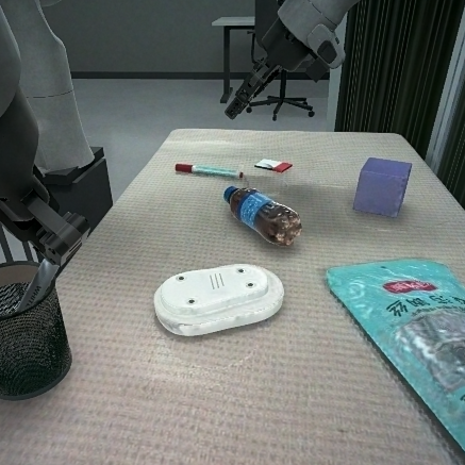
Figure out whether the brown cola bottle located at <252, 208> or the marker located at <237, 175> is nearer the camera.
brown cola bottle
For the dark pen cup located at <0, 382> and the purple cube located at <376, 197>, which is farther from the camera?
purple cube
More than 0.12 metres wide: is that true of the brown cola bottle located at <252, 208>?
no
